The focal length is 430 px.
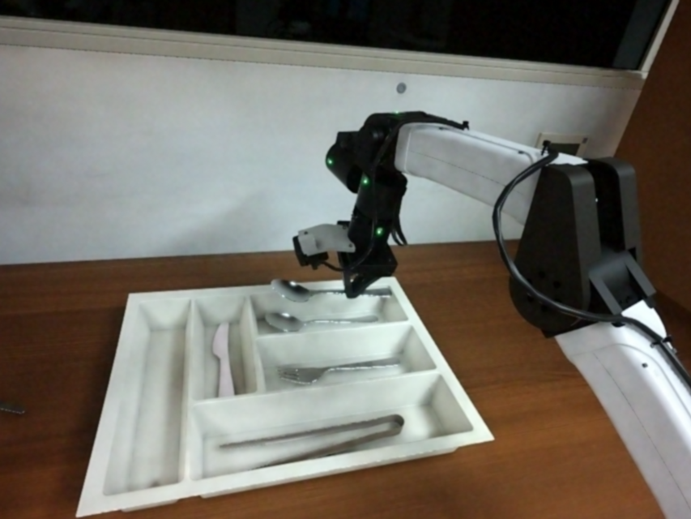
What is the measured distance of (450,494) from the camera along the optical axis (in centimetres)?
49.8

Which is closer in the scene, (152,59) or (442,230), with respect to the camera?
(152,59)

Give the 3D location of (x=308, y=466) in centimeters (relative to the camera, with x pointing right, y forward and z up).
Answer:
(-3.9, 44.9, -21.6)

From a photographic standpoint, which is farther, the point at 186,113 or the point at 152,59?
the point at 186,113

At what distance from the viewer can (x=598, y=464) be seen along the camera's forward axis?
0.56 metres

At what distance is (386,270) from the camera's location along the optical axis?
57.3 cm

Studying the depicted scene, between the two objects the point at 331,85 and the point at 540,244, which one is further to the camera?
the point at 331,85

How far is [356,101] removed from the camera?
77.3 cm

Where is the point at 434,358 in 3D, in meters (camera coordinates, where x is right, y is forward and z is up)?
(0.125, 0.609, -0.140)

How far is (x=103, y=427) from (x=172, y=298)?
227mm

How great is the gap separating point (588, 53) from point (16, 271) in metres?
1.18

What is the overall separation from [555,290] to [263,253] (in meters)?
0.64

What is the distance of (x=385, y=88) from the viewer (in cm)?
77.5

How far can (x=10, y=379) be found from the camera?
55.5 centimetres

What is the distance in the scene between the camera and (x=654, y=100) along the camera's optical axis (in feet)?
2.99

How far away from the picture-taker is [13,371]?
1.861ft

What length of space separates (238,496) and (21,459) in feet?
0.80

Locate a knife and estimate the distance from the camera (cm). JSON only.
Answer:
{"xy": [228, 388], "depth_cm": 56.9}
